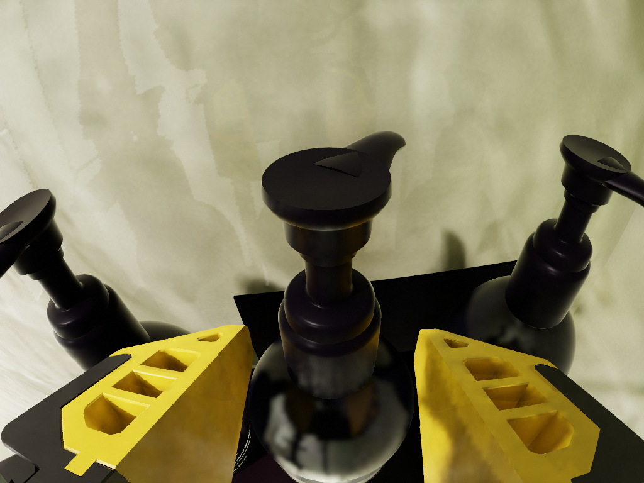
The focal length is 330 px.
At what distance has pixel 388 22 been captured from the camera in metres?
0.087

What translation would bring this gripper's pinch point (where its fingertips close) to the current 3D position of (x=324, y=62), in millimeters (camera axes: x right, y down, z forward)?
(-3, -86, 1)

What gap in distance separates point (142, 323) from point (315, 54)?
0.122m

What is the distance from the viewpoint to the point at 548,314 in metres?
0.099

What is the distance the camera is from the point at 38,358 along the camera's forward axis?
0.191 meters

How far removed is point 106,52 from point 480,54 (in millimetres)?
126

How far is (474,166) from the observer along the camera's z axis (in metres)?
0.124

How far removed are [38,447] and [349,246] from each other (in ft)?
0.212

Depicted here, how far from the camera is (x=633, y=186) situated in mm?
60

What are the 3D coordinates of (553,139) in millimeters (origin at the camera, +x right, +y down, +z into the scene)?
(102, -45, 117)

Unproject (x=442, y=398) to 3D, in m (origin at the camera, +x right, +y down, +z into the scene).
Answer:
(0.027, 0.035, 0.066)

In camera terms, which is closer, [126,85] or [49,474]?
[49,474]

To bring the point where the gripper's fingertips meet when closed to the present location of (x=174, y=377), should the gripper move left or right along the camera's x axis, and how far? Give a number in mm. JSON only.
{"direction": "left", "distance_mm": 33}

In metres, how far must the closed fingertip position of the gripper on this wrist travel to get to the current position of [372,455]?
0.045

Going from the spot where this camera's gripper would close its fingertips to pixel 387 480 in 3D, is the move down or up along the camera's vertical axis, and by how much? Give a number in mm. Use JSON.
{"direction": "down", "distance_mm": 98}

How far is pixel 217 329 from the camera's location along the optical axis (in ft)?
0.282

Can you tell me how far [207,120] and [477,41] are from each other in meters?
0.096

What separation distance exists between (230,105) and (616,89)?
169 millimetres

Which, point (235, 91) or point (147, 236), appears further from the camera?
point (147, 236)

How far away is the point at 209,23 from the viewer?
81mm

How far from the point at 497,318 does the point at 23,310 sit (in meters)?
0.269

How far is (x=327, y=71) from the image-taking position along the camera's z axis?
9.6 centimetres

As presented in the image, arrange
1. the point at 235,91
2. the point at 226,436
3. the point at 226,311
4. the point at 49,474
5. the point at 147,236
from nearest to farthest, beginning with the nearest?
the point at 49,474
the point at 226,436
the point at 235,91
the point at 147,236
the point at 226,311

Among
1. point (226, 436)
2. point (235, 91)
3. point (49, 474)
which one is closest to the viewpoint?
point (49, 474)

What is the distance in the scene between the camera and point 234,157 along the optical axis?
0.112 meters

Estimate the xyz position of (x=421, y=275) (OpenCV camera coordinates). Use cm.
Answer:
(4.9, 1.7, 15.9)
